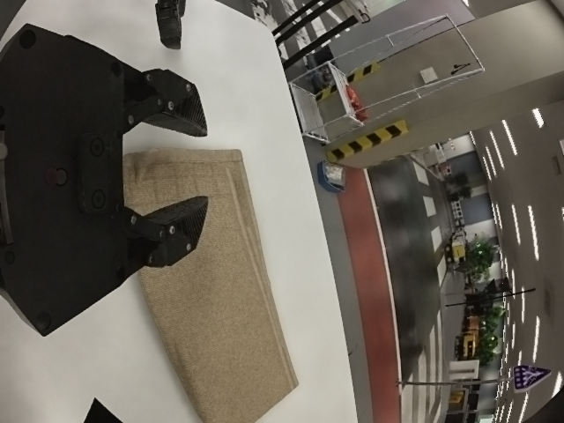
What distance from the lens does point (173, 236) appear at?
0.432ft

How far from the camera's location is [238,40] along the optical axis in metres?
0.464

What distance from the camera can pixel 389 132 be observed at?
1.819 metres

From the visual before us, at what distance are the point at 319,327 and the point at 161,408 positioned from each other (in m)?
0.309

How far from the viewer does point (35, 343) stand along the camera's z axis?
0.427 ft

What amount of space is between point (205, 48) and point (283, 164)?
276mm

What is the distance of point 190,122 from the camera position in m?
0.143

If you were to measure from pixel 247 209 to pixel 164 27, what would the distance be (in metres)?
0.275

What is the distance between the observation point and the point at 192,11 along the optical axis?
1.252 ft

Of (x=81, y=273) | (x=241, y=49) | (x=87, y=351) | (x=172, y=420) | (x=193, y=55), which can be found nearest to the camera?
(x=81, y=273)

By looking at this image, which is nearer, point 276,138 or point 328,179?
point 276,138

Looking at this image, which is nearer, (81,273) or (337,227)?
(81,273)

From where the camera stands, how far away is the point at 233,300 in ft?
0.968

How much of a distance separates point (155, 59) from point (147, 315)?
36.6 centimetres

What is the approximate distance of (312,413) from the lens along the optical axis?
355 mm

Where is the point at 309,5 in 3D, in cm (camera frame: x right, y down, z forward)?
(20.5, -152.2, 138.8)

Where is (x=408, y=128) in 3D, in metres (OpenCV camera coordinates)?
(1.016, -0.669, 1.743)
